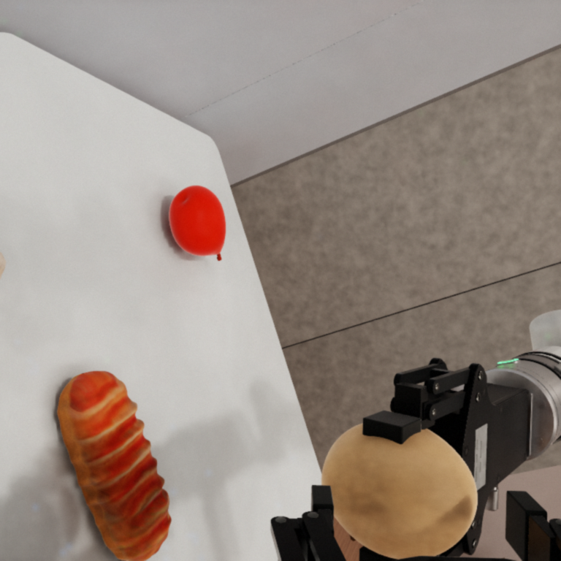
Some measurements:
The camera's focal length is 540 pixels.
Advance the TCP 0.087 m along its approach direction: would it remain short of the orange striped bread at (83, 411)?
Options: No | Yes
Yes
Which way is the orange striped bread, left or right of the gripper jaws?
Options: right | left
left
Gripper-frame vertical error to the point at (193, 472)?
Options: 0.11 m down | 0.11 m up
0.11 m down
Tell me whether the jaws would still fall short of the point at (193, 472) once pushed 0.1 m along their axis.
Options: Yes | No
Yes
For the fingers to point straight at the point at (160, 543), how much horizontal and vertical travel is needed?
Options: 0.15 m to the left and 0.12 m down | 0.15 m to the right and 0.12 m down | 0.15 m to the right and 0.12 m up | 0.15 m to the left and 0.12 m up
0.15 m to the left and 0.12 m down
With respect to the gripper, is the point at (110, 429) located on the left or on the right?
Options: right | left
left
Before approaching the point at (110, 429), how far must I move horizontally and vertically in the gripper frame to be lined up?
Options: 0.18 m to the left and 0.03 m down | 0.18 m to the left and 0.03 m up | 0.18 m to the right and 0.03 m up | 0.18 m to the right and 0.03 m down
0.18 m to the left and 0.03 m down
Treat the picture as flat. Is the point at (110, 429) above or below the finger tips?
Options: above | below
above
